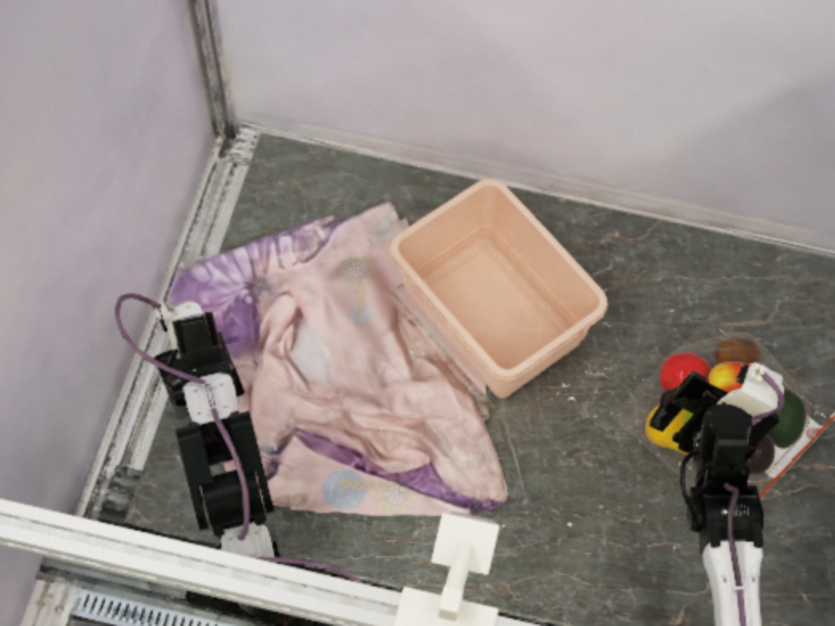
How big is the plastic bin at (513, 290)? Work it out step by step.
Actual span ≈ 29.8 cm
Edge pixels: (434, 210), (561, 356)
Apparent span = √((561 − 434)² + (356 − 210)²) = 194 px
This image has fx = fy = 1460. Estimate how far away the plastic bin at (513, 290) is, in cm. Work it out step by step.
Depth = focal length × actual span / apparent span = 1460 × 29.8 / 194 = 224.3 cm
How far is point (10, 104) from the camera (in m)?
1.63
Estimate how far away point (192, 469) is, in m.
1.74
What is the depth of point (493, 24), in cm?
214.8
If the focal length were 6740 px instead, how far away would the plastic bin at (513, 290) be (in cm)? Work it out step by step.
Depth = focal length × actual span / apparent span = 6740 × 29.8 / 194 = 1035.3 cm
